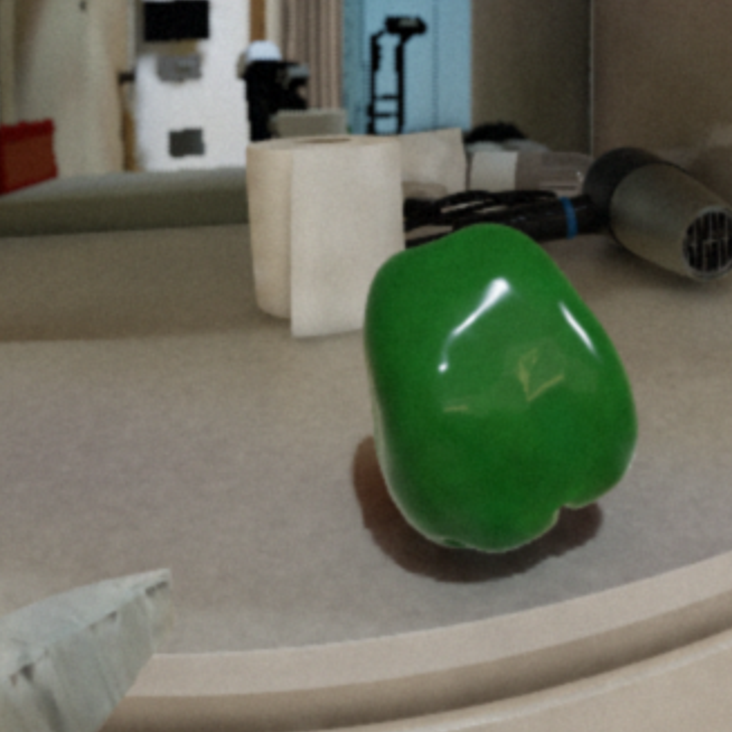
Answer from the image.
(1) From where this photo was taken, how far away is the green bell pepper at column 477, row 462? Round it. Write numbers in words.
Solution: Sixteen centimetres.
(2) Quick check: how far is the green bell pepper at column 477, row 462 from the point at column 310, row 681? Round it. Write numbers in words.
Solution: Eight centimetres.
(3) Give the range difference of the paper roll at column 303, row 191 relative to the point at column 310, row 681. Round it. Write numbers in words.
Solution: Eighteen centimetres.
